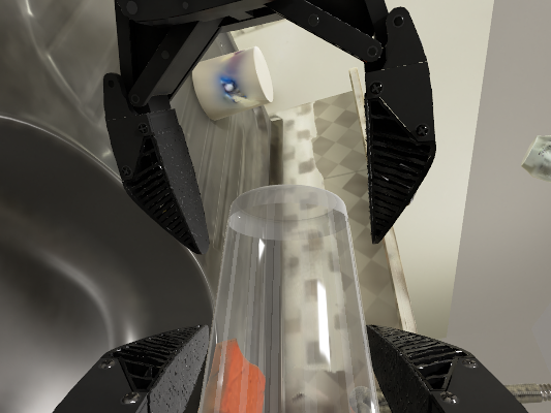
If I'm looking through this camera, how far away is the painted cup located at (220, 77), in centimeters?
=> roughly 44 cm
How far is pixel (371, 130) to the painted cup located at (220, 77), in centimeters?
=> roughly 34 cm
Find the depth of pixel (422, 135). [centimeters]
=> roughly 14 cm
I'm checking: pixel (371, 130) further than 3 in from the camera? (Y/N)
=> Y
